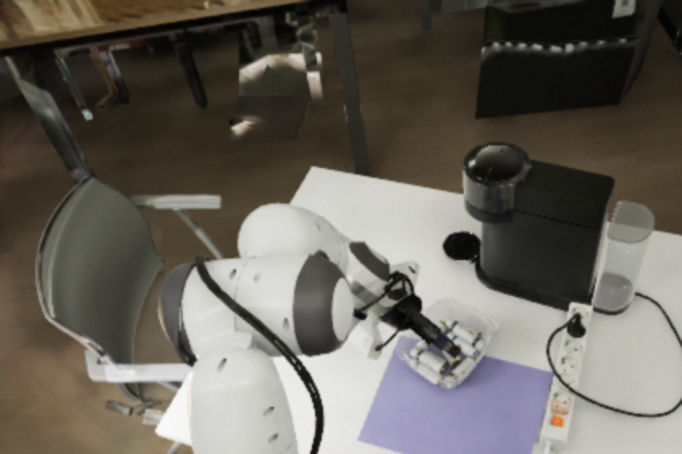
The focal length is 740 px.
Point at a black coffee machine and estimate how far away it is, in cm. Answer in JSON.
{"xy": [529, 202], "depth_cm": 141.5}
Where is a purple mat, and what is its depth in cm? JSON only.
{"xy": [469, 417], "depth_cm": 144.9}
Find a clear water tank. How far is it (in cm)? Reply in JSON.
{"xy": [627, 235], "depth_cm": 138.5}
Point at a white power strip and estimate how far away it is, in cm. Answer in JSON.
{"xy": [558, 424], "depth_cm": 138.8}
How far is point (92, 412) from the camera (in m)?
2.42
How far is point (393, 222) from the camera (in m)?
1.78
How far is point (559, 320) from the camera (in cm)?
156.6
